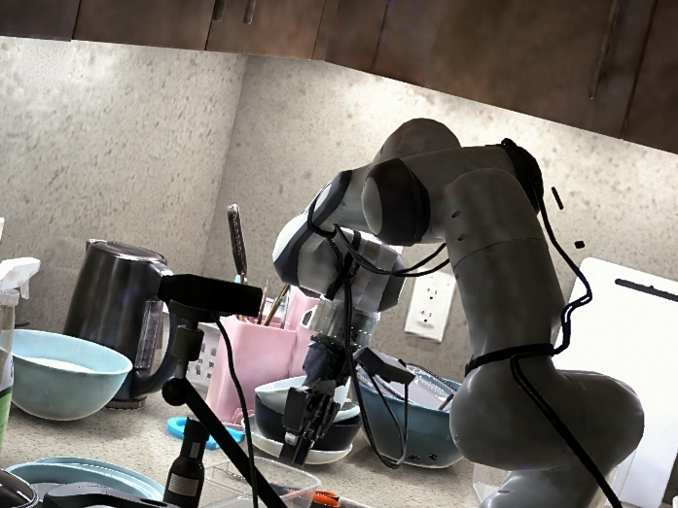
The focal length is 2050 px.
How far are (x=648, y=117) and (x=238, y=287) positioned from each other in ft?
4.144

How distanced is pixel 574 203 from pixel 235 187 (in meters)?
0.638

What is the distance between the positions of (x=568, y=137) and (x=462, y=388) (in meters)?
1.350

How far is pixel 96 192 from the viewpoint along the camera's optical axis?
3.339 meters

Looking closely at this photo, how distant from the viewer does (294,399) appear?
2815mm

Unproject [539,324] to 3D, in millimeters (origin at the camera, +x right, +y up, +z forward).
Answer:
(217, -77, 2222)

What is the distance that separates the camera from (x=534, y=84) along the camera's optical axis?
10.375 ft

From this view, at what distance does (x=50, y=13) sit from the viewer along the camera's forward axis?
251.9cm

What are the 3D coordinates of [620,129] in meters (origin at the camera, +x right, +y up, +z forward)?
(0.426, 0.189, 3.112)

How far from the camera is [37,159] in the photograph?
3.149 metres

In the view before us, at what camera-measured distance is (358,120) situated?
361.9cm

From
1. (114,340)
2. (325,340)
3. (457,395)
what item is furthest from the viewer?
(114,340)

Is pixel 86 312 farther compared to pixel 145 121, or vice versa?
pixel 145 121

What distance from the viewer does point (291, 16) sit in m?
3.141

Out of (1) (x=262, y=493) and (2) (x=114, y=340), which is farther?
(2) (x=114, y=340)

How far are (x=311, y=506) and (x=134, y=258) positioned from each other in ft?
1.718

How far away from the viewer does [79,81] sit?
3.197 metres
